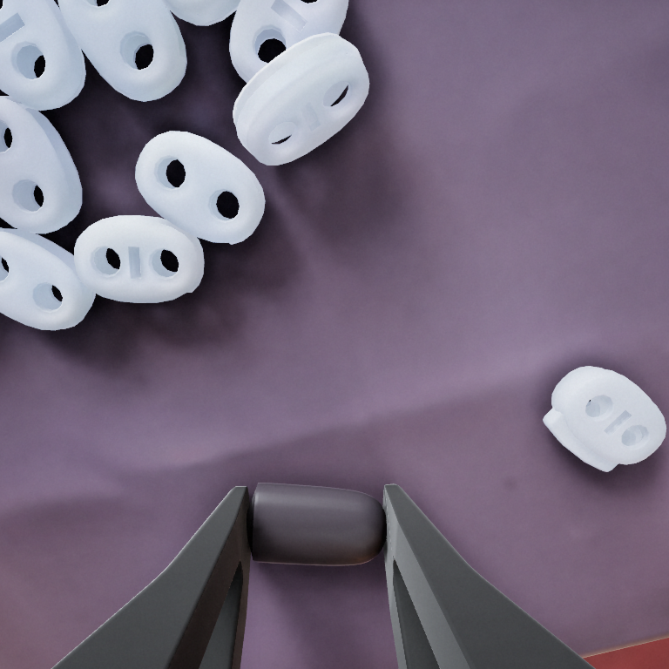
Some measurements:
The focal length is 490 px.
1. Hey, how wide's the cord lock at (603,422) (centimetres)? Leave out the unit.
2.3
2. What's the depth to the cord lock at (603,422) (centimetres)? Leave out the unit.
9.6
